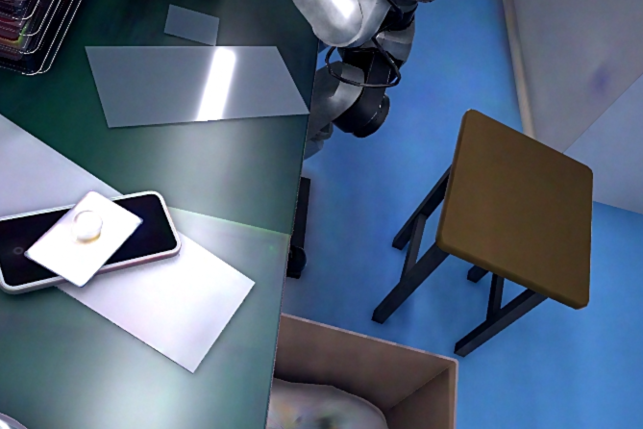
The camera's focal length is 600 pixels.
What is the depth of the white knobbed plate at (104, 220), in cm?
58.1
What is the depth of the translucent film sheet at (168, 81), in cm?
71.8
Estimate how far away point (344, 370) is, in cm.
112.2
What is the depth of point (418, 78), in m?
2.07
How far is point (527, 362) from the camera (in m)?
1.66
